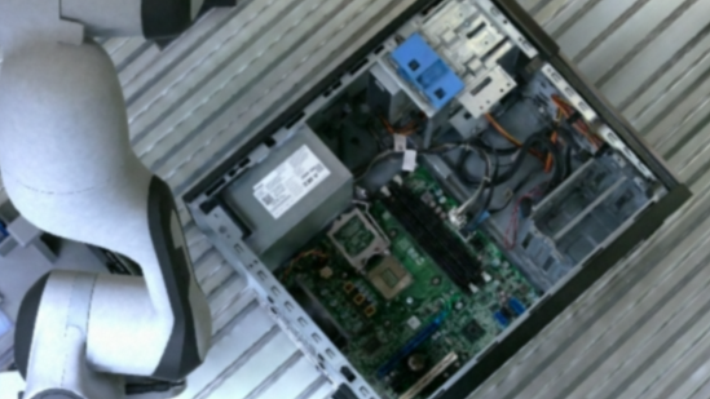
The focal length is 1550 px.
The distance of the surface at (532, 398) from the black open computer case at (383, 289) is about 0.2 m.
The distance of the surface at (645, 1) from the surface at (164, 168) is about 0.6 m.
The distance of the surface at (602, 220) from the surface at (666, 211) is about 0.2 m.
